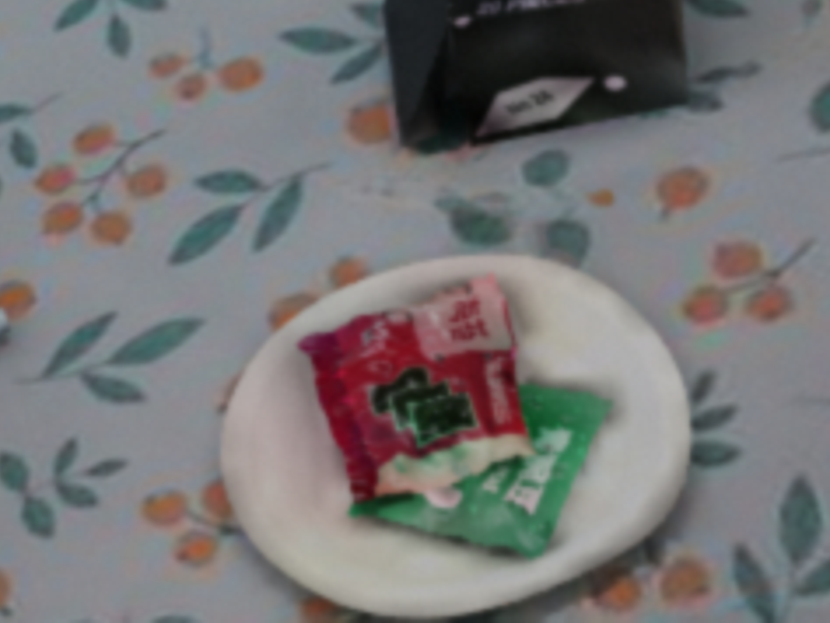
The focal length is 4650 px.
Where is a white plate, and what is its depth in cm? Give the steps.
Position in the image: (288, 502)
Opposite edges: (231, 510), (675, 362)
Size in the image = √((675 - 231)² + (510 - 362)²) = 468 px
Actual size ≈ 21.1 cm
Distance from the camera = focal length × actual size / size in the image = 4650 × 21.1 / 468 = 209.6 cm
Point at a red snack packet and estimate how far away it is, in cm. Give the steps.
Position in the image: (453, 348)
Opposite edges: (329, 423), (514, 365)
Size in the image = √((514 - 329)² + (423 - 365)²) = 194 px
Actual size ≈ 8.8 cm
Distance from the camera = focal length × actual size / size in the image = 4650 × 8.8 / 194 = 210.9 cm
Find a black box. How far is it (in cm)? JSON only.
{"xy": [513, 89], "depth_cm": 222.2}
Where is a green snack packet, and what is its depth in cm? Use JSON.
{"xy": [513, 512], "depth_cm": 206.0}
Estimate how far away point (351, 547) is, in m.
2.077
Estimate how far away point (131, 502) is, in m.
2.129
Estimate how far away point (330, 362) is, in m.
2.142
